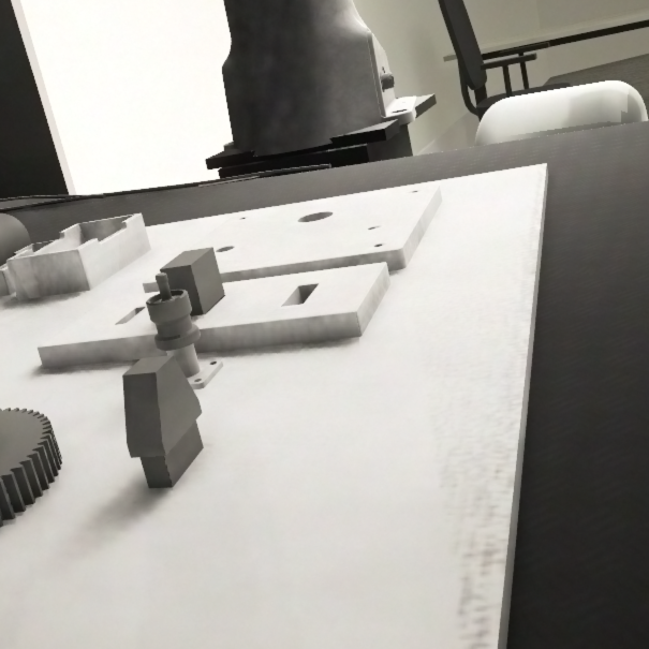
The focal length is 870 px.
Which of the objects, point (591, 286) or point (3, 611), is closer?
point (3, 611)

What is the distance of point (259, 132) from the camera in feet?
2.47

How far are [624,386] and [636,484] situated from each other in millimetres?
44

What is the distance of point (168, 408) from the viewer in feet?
0.66

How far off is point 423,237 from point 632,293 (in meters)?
0.11

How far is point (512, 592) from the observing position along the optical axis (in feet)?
0.51

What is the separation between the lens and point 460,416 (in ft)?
0.67

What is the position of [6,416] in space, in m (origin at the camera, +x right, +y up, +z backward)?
(-0.087, -0.025, -0.237)

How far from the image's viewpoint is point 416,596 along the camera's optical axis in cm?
14.7

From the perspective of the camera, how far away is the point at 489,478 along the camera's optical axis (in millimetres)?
177

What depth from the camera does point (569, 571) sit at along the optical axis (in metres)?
0.16

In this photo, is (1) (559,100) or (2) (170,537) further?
(1) (559,100)

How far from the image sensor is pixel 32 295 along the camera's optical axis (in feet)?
1.34

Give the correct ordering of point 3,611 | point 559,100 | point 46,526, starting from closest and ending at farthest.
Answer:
point 3,611 < point 46,526 < point 559,100

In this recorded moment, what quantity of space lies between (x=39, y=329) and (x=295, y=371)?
14.9cm

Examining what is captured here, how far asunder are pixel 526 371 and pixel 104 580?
0.11 metres

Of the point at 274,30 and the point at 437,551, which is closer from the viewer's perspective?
the point at 437,551

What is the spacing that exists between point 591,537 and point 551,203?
0.26m

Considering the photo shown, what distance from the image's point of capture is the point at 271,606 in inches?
6.02

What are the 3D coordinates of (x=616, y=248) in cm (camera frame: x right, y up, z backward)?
(10.6, 2.8, -31.8)

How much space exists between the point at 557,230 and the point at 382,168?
0.786ft

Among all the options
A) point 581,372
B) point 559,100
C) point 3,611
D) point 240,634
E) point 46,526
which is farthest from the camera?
point 559,100

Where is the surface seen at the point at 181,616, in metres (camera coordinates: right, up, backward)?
(-0.025, -0.051, -0.155)
